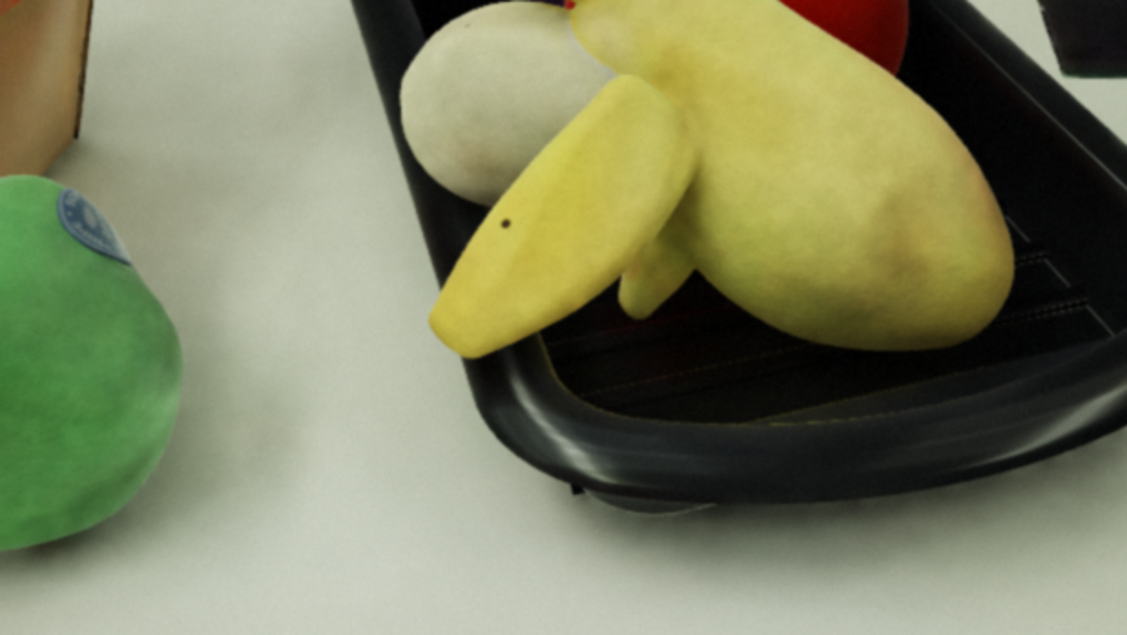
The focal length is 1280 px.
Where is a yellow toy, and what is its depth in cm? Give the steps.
Position in the image: (677, 121)
Edges: (412, 151), (962, 142)
Size in the image = √((962 − 412)² + (151 − 142)²) = 550 px
True size ≈ 10.7 cm
Depth = focal length × true size ÷ size in the image = 1280 × 10.7 ÷ 550 = 24.9 cm
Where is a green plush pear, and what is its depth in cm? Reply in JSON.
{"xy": [2, 411], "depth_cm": 21.1}
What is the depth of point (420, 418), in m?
0.265
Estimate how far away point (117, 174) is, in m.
0.337
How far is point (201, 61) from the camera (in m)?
0.381
